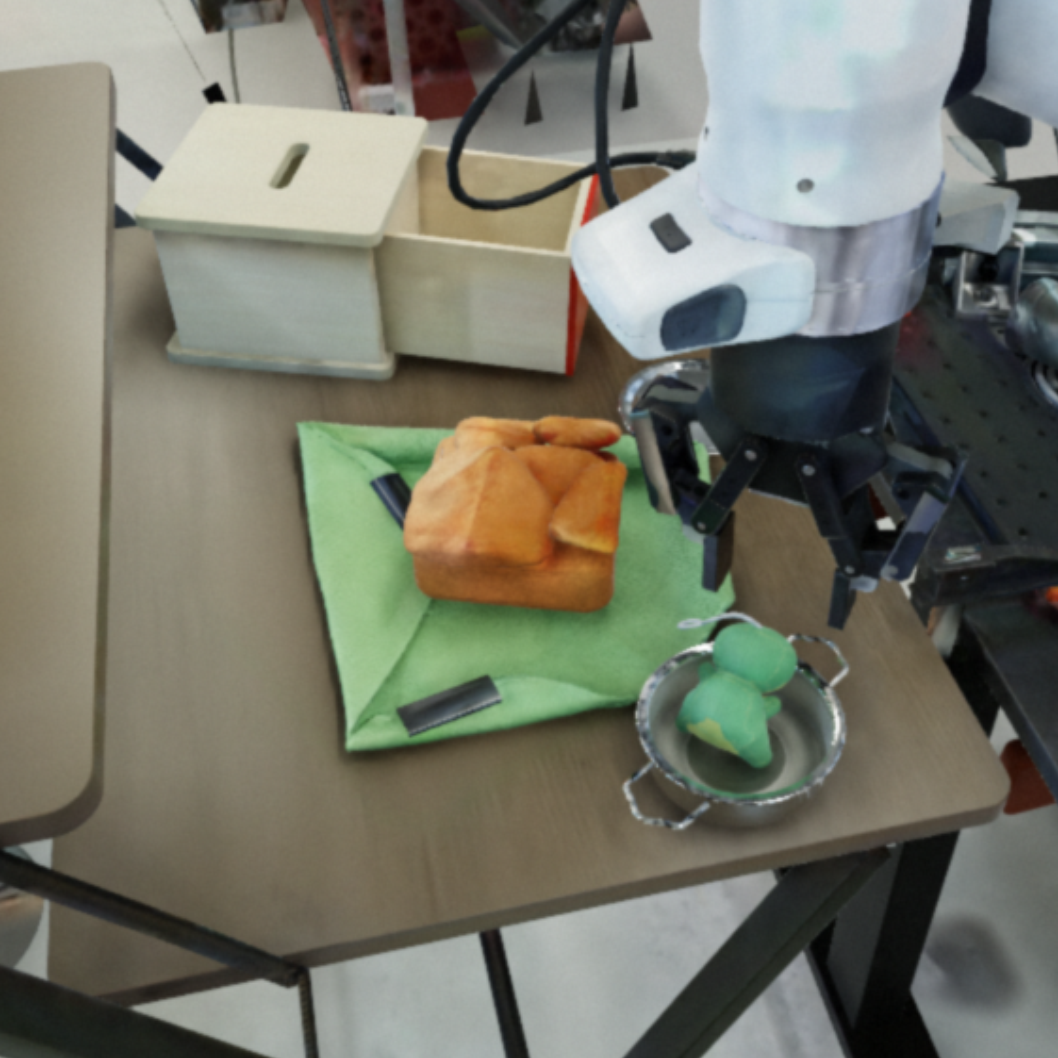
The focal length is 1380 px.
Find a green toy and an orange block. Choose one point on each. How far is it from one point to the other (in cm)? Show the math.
Green toy: at (755, 666), depth ≈ 65.6 cm
Orange block: at (521, 513), depth ≈ 71.1 cm
Offset across the image ≈ 13.6 cm
Depth offset = 71.1 − 65.6 = 5.5 cm
Straight-line distance = √(offset across the image² + depth offset²) = √(13.6² + 5.5²) = 14.7 cm
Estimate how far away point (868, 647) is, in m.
0.727
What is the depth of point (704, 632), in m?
0.726
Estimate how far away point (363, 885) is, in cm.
62.4
